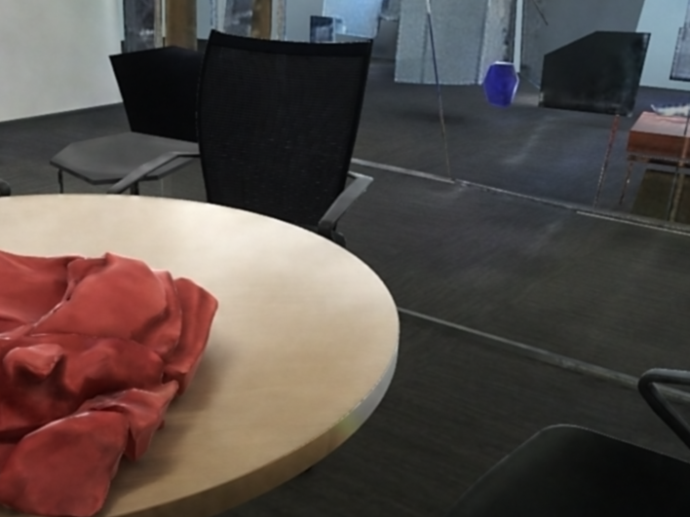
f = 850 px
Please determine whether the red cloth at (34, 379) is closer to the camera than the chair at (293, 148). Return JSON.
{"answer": true}

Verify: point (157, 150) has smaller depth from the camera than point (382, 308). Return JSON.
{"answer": false}

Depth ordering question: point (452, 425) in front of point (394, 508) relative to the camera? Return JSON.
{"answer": false}

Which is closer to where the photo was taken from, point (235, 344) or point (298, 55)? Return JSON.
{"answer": "point (235, 344)"}

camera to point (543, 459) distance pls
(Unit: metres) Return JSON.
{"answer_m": 1.23}

